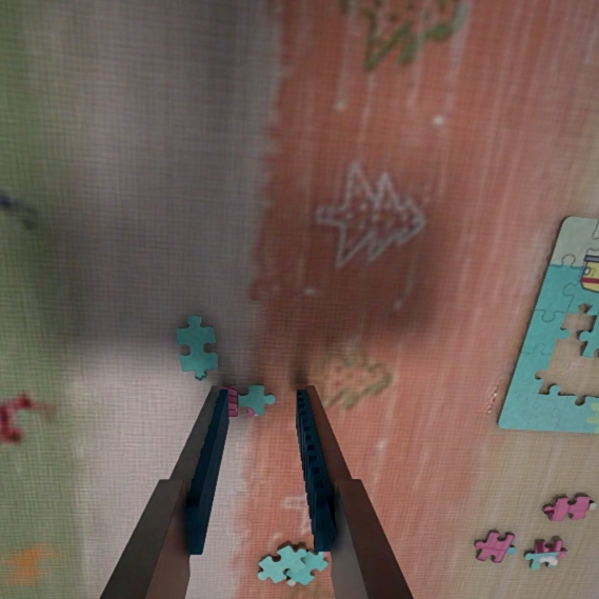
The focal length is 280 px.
For the fingertips, which is closer: the spot at pixel (514, 66) or the spot at pixel (586, 28)? That would be the spot at pixel (514, 66).
